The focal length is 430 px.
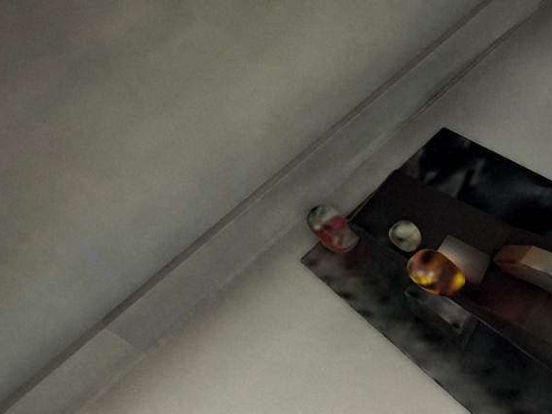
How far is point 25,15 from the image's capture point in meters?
0.294

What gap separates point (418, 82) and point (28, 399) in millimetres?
675

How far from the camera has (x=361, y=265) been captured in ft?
1.915

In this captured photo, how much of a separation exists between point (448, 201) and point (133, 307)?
0.400 meters

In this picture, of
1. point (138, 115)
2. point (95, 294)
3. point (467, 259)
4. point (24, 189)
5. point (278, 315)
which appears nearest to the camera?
point (24, 189)

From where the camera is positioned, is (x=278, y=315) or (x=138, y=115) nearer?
(x=138, y=115)

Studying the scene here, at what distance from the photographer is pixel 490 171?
624 millimetres

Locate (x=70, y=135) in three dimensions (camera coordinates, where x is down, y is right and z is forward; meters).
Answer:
(-0.061, -0.176, 0.362)

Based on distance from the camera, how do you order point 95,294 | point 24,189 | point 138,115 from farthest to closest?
point 95,294
point 138,115
point 24,189

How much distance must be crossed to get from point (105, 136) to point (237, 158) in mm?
169

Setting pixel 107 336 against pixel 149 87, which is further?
pixel 107 336

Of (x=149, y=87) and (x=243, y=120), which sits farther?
(x=243, y=120)

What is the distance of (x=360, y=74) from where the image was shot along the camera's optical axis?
58.5 cm

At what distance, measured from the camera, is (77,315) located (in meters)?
0.482

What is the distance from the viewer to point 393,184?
0.561 meters

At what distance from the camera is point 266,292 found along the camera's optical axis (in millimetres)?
595

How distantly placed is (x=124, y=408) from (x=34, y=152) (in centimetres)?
36.2

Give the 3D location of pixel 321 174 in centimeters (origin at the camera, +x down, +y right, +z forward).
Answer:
(-4.7, 6.6, 63.2)

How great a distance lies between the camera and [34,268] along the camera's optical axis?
41.1cm

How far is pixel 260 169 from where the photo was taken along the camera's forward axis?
0.554m

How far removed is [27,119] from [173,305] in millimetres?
314

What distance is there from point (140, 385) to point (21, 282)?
0.757ft

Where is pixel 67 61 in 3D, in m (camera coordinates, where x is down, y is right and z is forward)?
(-0.113, -0.162, 0.329)
